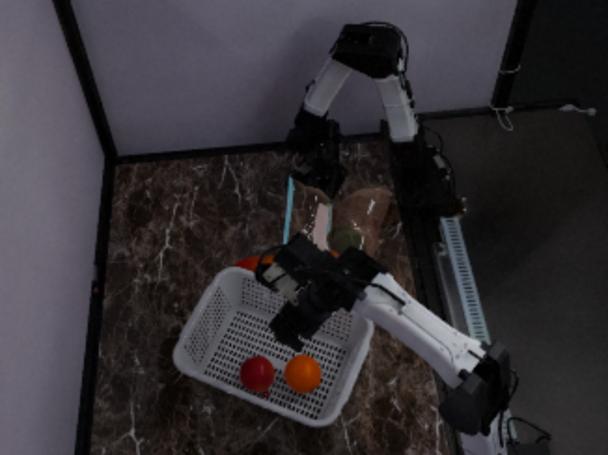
1. Estimate the distance between the camera and the point at (290, 450).
4.7 ft
2. What is the Euclidean distance between the point at (290, 450) and the grey plastic basket near (230, 289)?
1.2 ft
3. Which lies at a shorter distance from the camera: the point at (148, 250) or the point at (545, 437)?
the point at (545, 437)
4. Give me the depth of the point at (513, 122).
6.4 ft
5. Camera distance of the grey plastic basket near (230, 289)?
5.2 ft
6. What is the depth value of the point at (105, 401)?
4.8 ft
